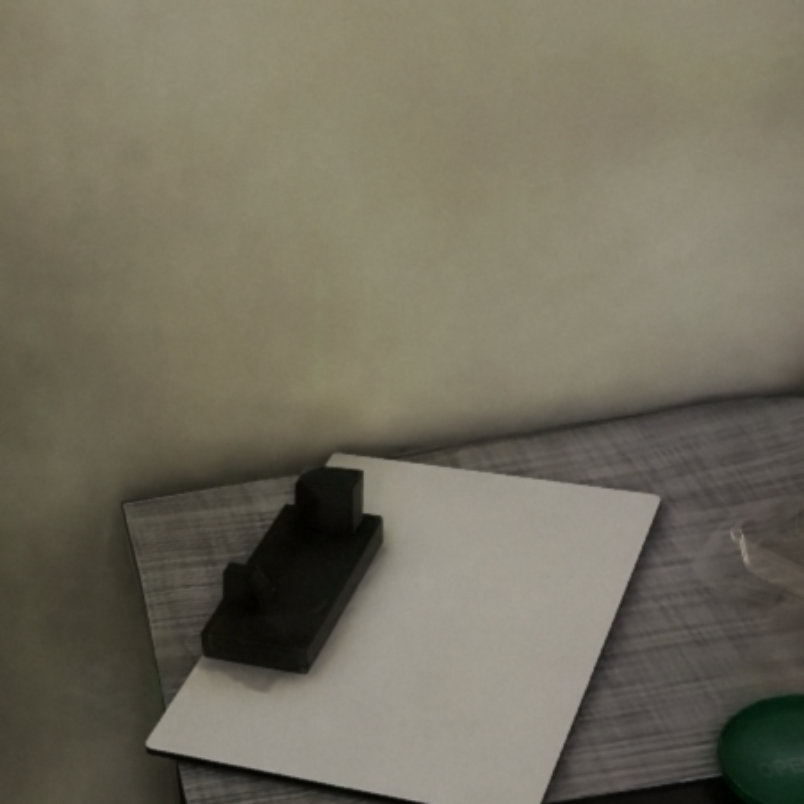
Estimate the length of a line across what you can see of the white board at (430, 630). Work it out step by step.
Real span: about 20.3 cm
Edge pixels: (223, 588), (598, 664)
Apparent span = sqrt((598 - 223)^2 + (664 - 588)^2) = 383 px
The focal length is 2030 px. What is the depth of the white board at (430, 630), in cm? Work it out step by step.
Depth = focal length * real span / apparent span = 2030 * 20.3 / 383 = 107.6 cm
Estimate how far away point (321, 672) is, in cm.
107.8
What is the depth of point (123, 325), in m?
1.211
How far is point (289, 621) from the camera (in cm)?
109.1
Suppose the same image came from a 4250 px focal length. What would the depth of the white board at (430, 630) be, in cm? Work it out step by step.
Depth = focal length * real span / apparent span = 4250 * 20.3 / 383 = 225.3 cm
